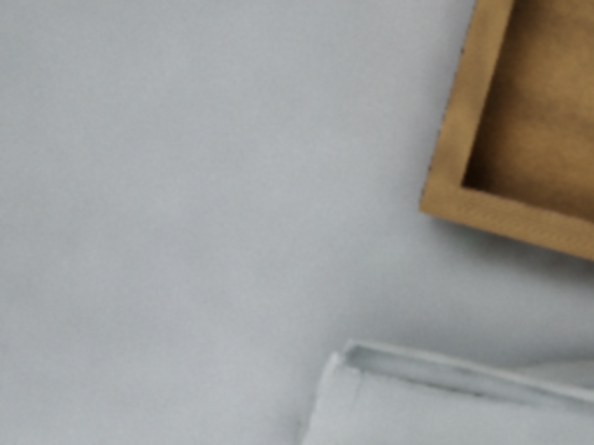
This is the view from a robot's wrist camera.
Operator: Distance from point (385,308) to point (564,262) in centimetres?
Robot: 5.1 centimetres
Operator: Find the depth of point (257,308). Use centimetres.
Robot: 19.6 centimetres
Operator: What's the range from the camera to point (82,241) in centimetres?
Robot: 20.3 centimetres
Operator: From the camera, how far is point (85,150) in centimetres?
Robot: 20.0 centimetres
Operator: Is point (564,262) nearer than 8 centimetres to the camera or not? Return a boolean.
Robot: False
